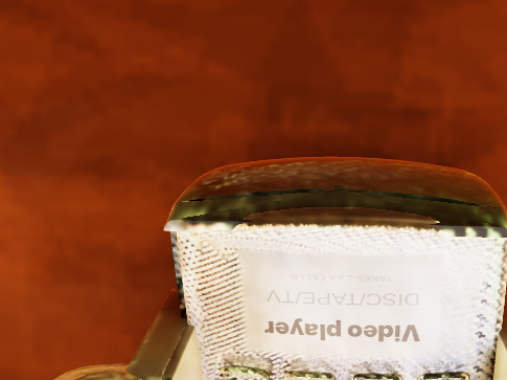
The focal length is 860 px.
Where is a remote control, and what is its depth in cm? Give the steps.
Position in the image: (338, 286)
Opposite edges: (198, 344), (496, 344)
Apparent size = 496 - 198 = 298 px
True size ~ 4.7 cm
Depth = focal length * true size / apparent size = 860 * 4.7 / 298 = 13.6 cm
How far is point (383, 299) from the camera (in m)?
0.128
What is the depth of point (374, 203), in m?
0.124
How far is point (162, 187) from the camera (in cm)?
18.3
